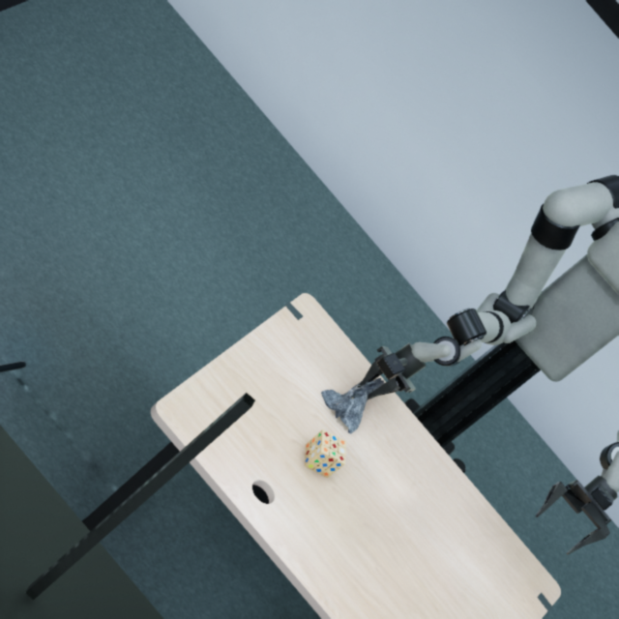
Query: camera distance: the point at (417, 262) less than the grey cloth at pixel (347, 409)?
Result: No.
Query: What's the distance from my viewpoint to the point at (186, 471) (meters)? No need to be exact. Reply in plain English.
Result: The depth is 5.2 metres.
Query: Depth to the wooden puzzle cube at pixel (321, 457), please. Use meters. No need to be exact. Reply in plain English.
Result: About 4.3 metres from the camera.
Query: Which has the lower depth value, the point at (389, 437) or the point at (141, 318)? Reply in plain English.
Result: The point at (389, 437), I think.
Query: The wooden puzzle cube at pixel (321, 457) is how far from the point at (347, 241) (meters)? No need to be exact. Reply in plain English.
Result: About 1.8 metres apart.
Query: Taking 10 metres as the threshold, is the point at (470, 412) beyond it from the camera?
Result: No.
Query: From where this photo was taken, how far away is the point at (275, 77) (meters)? No need to be exact. Reply in plain English.
Result: The camera is 6.2 metres from the point at (275, 77).
Query: Is the point at (347, 241) more than 9 metres from where the picture was taken?
Result: No.
